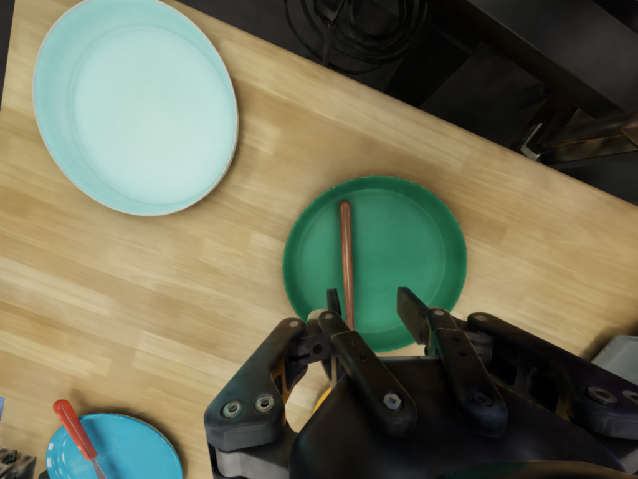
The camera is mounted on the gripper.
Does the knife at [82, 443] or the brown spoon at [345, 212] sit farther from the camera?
The knife is further away.
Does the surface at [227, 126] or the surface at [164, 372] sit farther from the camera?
The surface at [164, 372] is further away.
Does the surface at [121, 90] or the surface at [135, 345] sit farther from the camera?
The surface at [135, 345] is further away.
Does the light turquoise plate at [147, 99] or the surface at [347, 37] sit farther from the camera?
The surface at [347, 37] is further away.
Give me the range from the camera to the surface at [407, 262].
About 238 mm from the camera.
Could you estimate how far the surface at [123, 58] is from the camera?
Its depth is about 208 mm.
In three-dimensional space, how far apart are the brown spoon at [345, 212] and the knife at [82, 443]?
Roughly 419 mm.
